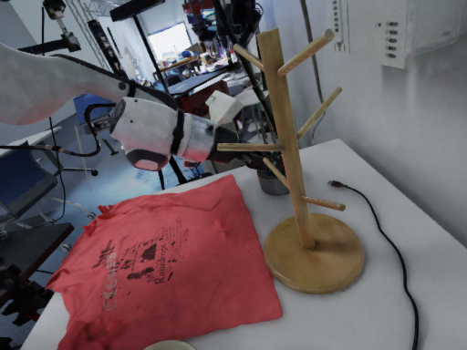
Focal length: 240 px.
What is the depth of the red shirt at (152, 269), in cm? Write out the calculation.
True size ~ 44.0 cm
Edges: (55, 291), (260, 245)
Apparent size = sqrt((260 - 55)**2 + (291 - 245)**2) = 210 px
Distance from the camera = focal length * true size / apparent size = 240 * 44.0 / 210 = 50.3 cm
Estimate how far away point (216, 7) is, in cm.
87.8
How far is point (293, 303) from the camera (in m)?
0.35
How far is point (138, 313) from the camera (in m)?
0.40
